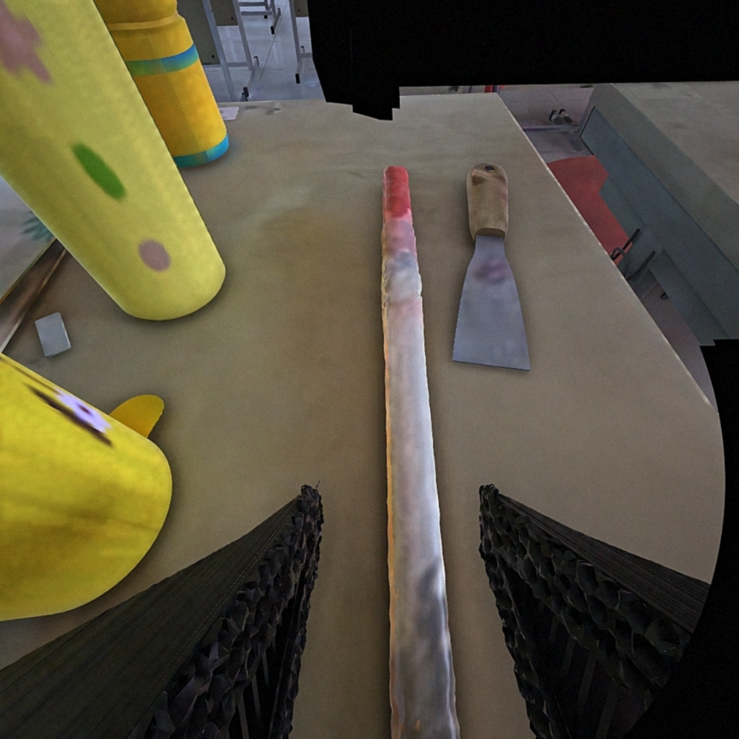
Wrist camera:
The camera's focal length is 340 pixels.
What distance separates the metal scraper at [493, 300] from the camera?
7.7 inches
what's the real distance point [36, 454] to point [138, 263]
4.2 inches
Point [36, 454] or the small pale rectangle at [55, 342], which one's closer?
Point [36, 454]
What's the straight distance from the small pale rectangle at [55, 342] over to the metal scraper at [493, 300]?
9.6 inches
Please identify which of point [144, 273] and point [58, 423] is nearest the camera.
Point [58, 423]
